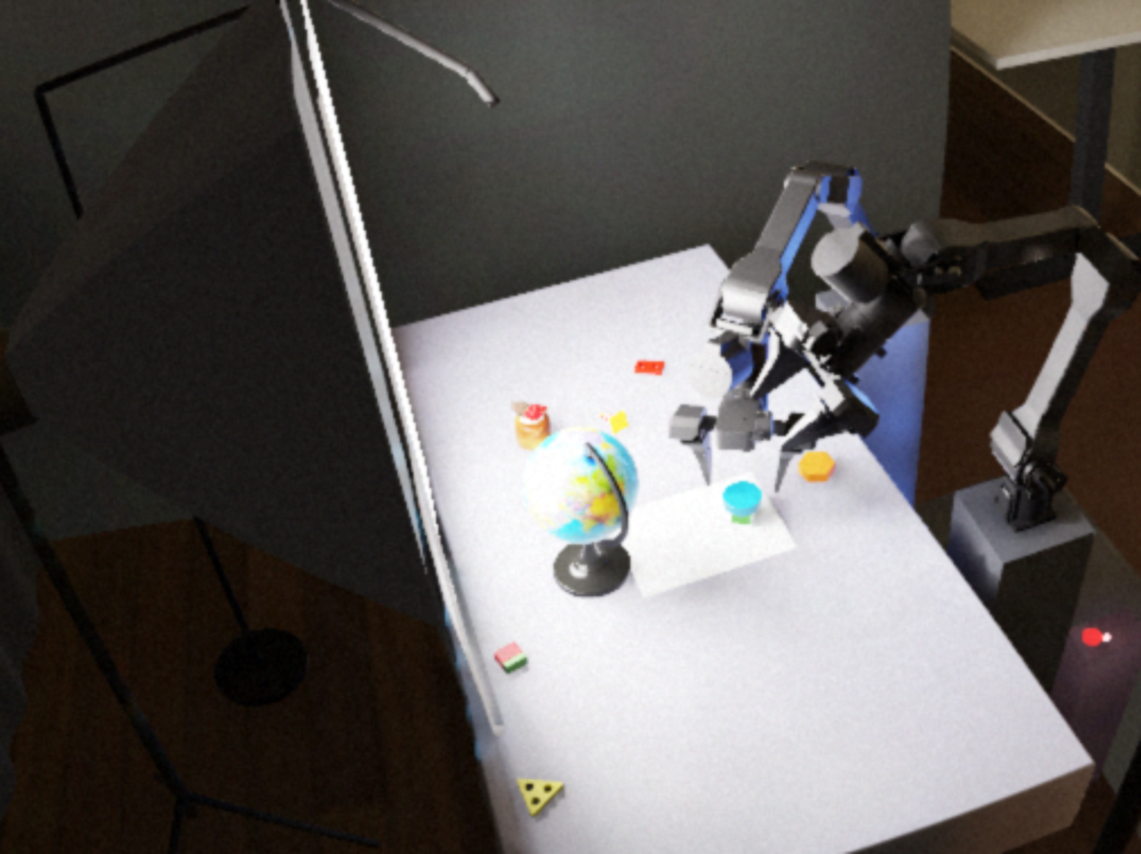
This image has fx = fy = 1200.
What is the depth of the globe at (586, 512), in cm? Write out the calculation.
Actual span ≈ 12.2 cm
Edges: (529, 512), (632, 512)
Apparent span = 632 - 529 = 103 px
Distance = focal length × actual span / apparent span = 1200 × 12.2 / 103 = 142.1 cm
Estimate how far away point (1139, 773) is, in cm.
54.6
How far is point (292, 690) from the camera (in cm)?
231.2
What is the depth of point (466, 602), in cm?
146.1
